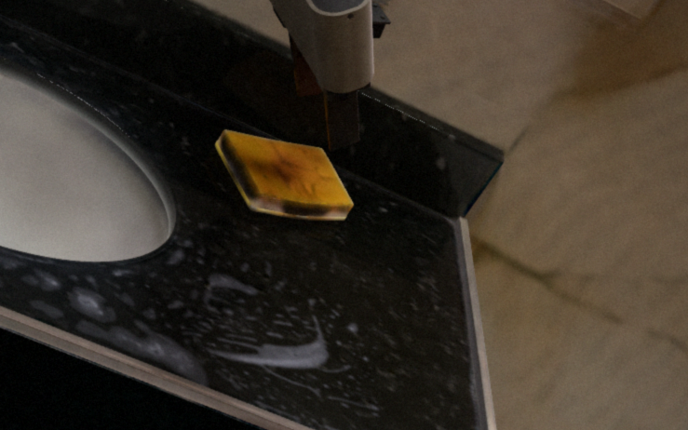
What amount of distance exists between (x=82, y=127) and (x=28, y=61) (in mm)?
72

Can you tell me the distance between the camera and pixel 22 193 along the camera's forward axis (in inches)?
51.61

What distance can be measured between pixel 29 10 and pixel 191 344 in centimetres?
38.1

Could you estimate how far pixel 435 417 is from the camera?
46.80 inches

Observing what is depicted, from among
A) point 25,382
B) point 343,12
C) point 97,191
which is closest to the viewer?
point 25,382

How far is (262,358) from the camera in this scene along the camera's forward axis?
113.4cm

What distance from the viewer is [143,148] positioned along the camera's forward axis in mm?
1273

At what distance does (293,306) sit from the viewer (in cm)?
120.7

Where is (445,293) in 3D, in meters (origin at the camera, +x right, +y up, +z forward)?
(0.090, -0.070, 1.339)

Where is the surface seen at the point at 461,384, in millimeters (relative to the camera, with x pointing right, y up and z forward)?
(97, -140, 1242)

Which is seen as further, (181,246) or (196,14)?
(196,14)

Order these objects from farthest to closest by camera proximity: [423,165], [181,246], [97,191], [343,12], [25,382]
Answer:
[423,165], [97,191], [181,246], [343,12], [25,382]

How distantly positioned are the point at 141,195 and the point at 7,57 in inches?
6.37

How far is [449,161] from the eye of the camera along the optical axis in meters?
1.41

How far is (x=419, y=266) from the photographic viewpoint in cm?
135.2

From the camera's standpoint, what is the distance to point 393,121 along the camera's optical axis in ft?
4.54

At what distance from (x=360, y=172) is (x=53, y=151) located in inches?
11.33

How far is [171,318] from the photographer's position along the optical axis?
111.6 centimetres

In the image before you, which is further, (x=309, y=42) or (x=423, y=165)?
(x=423, y=165)

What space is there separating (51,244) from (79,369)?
0.916ft

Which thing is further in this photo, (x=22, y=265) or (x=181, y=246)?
(x=181, y=246)

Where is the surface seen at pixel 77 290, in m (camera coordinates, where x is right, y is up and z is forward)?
(-0.192, -0.055, 1.086)

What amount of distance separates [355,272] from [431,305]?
0.08 metres
